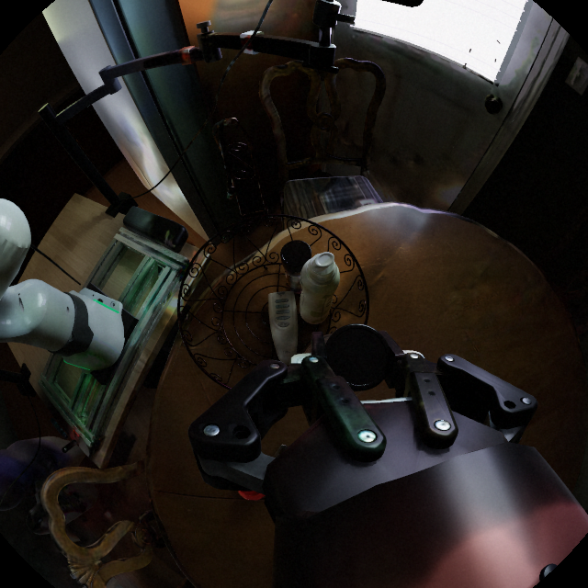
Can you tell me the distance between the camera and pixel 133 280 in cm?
52.8

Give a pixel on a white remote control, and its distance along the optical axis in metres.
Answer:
(284,344), 0.442 metres

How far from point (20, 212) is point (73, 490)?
1.445 metres

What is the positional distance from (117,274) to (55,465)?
1.012 m

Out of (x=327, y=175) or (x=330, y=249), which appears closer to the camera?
(x=330, y=249)

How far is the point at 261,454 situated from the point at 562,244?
1215mm

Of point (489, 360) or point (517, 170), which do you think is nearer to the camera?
point (489, 360)

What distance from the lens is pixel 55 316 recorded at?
0.953 ft

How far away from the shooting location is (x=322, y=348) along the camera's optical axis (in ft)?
0.450

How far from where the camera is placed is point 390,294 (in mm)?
506

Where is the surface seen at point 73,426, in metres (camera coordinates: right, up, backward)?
(-0.525, -0.316, -0.404)

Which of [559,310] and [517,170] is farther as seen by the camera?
[517,170]

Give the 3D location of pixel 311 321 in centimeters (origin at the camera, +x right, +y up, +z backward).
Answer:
(3.2, -4.8, -45.7)

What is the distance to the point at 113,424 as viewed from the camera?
447 millimetres

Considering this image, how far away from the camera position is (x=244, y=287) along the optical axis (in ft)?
1.674

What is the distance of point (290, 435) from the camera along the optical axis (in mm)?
420

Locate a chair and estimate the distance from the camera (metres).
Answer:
(322, 197), 0.960 metres

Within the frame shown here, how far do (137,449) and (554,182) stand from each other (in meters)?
2.300

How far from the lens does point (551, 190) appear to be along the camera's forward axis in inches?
24.30

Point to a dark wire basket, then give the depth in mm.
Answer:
[222,147], 162 mm
